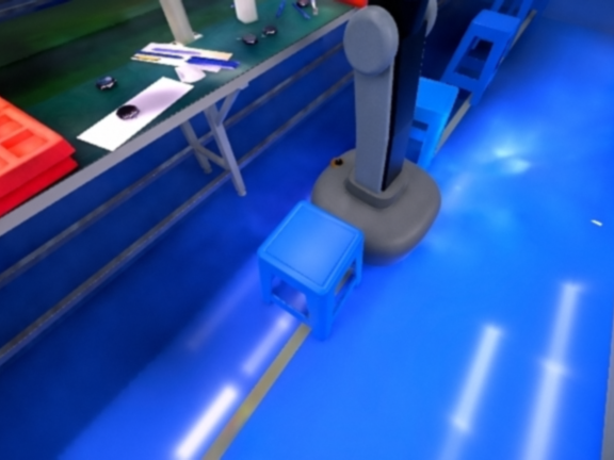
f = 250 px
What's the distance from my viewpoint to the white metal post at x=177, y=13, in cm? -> 75.1
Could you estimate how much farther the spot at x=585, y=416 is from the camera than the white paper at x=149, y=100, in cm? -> 22.5
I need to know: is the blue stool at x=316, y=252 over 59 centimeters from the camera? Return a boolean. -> True
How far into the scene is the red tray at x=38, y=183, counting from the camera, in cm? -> 50.9
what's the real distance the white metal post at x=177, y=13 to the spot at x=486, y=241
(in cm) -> 156.5
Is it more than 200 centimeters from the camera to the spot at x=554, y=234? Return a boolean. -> False
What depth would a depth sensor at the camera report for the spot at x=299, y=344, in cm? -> 105.6
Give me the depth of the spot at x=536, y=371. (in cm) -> 96.7
